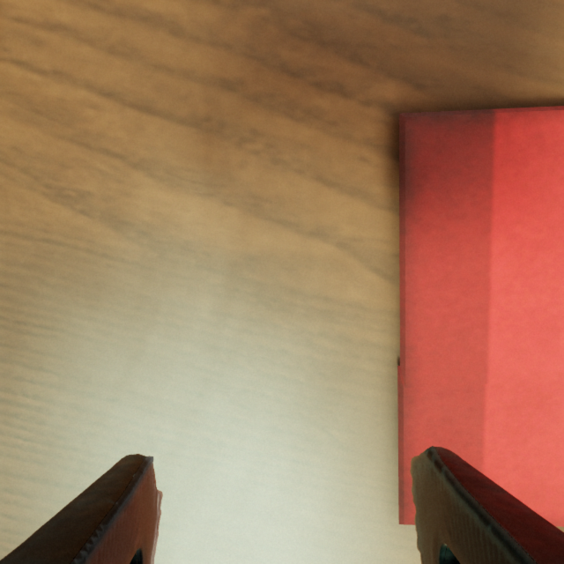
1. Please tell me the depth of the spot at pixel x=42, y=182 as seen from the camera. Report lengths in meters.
0.156
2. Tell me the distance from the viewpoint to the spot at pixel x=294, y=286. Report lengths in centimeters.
16.3
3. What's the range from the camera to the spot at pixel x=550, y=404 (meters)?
0.165
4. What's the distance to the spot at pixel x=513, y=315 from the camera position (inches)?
6.3
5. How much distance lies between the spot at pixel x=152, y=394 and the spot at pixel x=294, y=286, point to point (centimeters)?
5.3
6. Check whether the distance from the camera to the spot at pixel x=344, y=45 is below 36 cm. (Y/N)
Y
